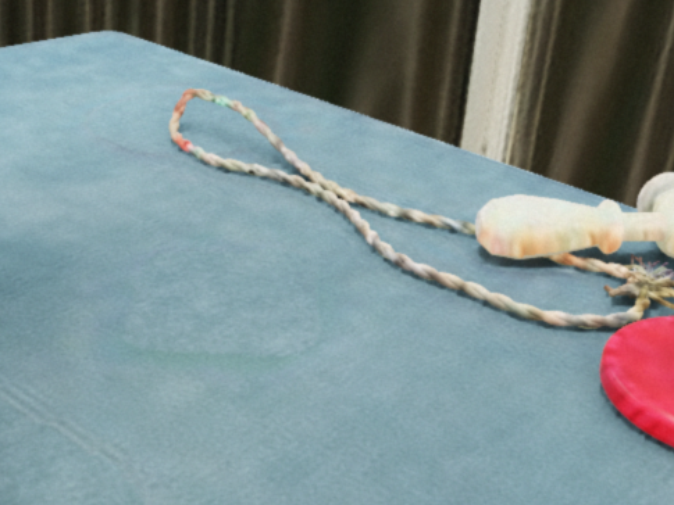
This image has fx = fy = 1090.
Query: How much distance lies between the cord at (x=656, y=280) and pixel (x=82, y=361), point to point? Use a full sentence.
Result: Measured in 3D, the distance from the cord at (x=656, y=280) to pixel (x=82, y=361) is 26.4 centimeters.
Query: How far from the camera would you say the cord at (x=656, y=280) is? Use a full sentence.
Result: In camera coordinates, the cord at (x=656, y=280) has a depth of 50.8 centimeters.
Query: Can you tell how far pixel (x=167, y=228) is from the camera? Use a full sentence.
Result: In camera coordinates, pixel (x=167, y=228) has a depth of 53.7 centimeters.
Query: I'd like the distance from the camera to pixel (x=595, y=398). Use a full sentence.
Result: From the lens, pixel (x=595, y=398) is about 42.6 centimeters away.
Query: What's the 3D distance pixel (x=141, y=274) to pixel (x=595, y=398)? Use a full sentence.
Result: The actual distance between pixel (x=141, y=274) and pixel (x=595, y=398) is close to 20.6 centimeters.
